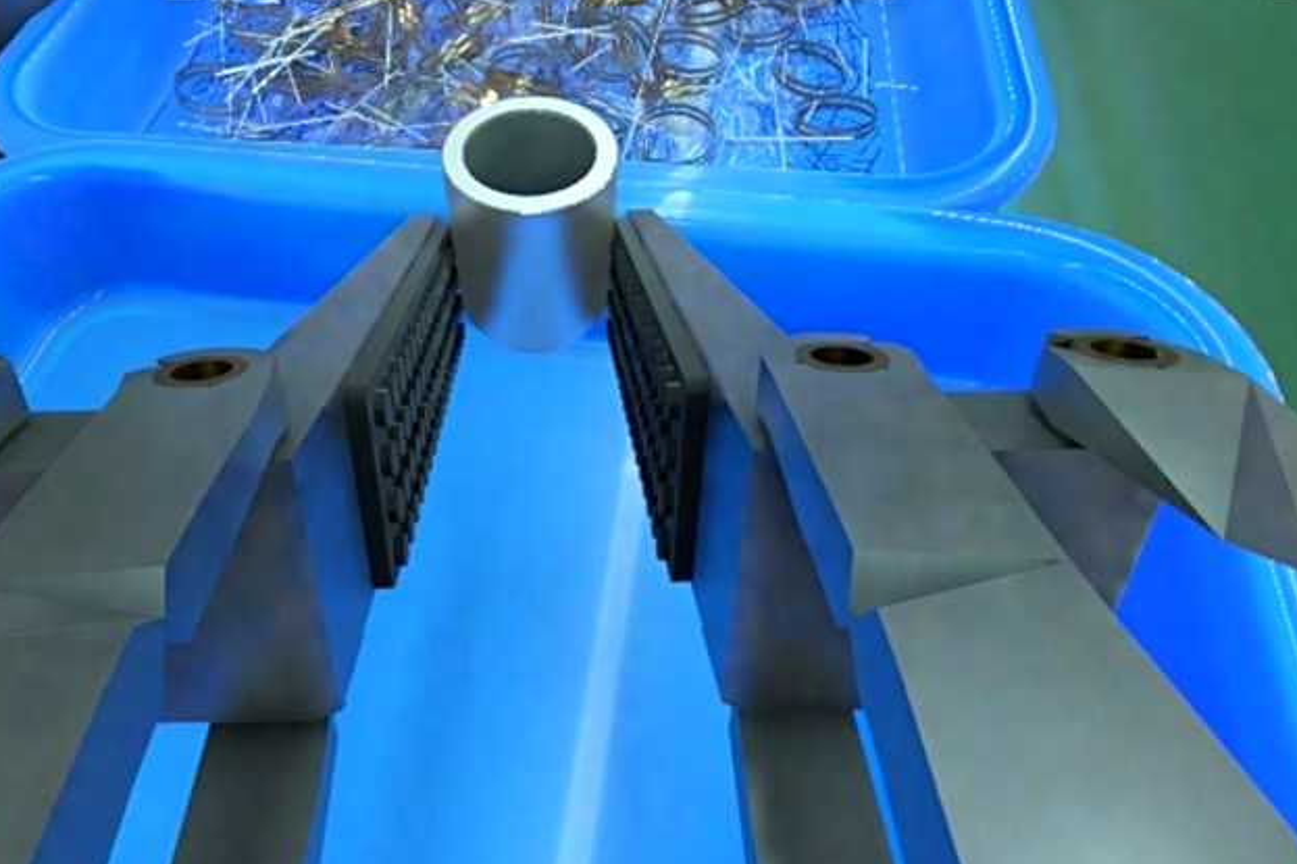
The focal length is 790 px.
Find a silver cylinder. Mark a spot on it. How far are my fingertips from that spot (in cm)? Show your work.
Where the fingertips would meet: pixel (534, 280), depth ~ 13.0 cm
Silver cylinder: pixel (513, 277), depth ~ 11.5 cm
Forward = object depth - fingertip depth = 11.5 - 13.0 = -1.5 cm
Right of the fingertips ~ -0.3 cm
Down from the fingertips ~ 0.3 cm
Straight-line distance = sqrt(forward**2 + right**2 + down**2) = sqrt((-1.5)**2 + (-0.3)**2 + 0.3**2) = 1.6 cm
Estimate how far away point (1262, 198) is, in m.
0.25
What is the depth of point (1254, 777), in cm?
12.2
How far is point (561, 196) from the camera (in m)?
0.11
